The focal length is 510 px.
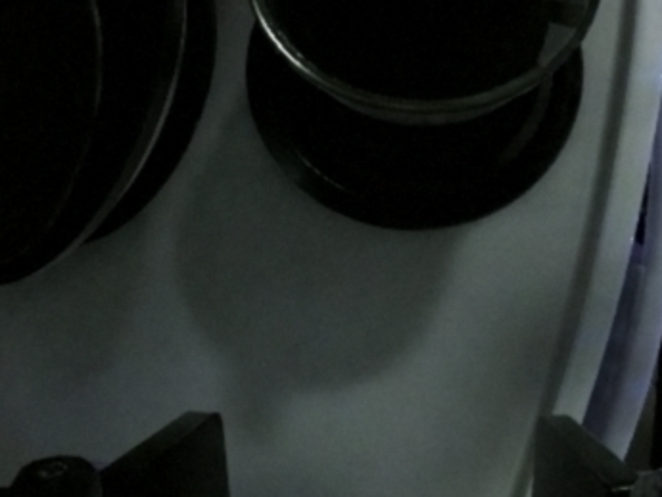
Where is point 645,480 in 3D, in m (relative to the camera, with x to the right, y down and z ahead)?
(0.035, 0.026, 0.045)

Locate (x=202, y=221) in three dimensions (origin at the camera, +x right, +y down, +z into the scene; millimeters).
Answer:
(-77, -17, 296)

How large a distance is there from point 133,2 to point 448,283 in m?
0.251

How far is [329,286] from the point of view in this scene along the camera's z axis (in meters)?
0.287

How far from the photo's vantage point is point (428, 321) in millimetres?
280

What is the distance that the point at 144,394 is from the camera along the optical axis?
31.9 cm

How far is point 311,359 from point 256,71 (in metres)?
0.170

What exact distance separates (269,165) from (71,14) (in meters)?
0.164

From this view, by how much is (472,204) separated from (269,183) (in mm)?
114

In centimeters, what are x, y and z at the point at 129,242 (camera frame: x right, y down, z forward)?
(-12.9, -0.6, 30.7)

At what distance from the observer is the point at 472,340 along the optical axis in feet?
0.907

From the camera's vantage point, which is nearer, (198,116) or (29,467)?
(29,467)

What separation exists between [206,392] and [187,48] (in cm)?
21.7

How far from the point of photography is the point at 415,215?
27.0cm

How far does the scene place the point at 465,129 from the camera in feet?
0.824

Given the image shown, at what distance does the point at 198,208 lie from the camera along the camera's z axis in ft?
0.970

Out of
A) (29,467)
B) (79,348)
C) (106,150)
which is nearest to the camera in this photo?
(29,467)

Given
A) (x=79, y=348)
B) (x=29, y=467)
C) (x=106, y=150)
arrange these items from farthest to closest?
(x=79, y=348) > (x=106, y=150) > (x=29, y=467)

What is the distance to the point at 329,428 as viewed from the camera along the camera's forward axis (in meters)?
0.299

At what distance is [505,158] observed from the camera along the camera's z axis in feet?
0.816

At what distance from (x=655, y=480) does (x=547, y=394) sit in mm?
249

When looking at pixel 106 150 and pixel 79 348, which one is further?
pixel 79 348

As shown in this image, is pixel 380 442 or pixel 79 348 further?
pixel 79 348
